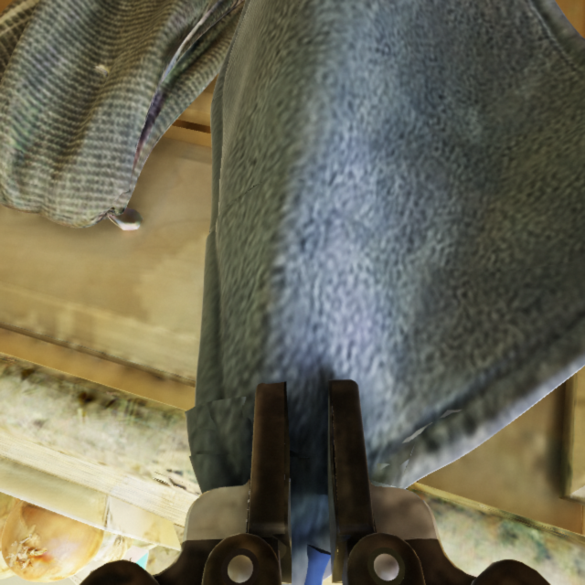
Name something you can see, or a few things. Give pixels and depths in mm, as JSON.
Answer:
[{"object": "onion", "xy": [26, 539], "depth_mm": 495}, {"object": "tray", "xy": [30, 482], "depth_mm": 537}]

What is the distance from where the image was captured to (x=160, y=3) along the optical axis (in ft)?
0.932

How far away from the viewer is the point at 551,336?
132 mm

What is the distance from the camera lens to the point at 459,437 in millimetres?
124

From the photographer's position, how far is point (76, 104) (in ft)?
0.886

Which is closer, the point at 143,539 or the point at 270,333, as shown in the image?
the point at 270,333

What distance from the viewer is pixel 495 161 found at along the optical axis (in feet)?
0.585

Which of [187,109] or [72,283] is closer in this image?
[72,283]

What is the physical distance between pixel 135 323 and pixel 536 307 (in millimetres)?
182

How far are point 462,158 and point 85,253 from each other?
19.5cm

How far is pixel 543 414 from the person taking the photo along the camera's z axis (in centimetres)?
24.4

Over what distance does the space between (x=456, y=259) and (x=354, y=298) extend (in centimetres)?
4.1

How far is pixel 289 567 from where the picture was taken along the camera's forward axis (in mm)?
98

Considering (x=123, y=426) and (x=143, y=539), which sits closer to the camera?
(x=123, y=426)

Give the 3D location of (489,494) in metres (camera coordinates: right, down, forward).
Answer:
(0.087, 0.089, 0.227)

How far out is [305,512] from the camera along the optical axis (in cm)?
11.6

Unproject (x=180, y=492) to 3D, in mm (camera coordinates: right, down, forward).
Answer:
(-44, 79, 204)

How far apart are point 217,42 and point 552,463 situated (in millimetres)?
303
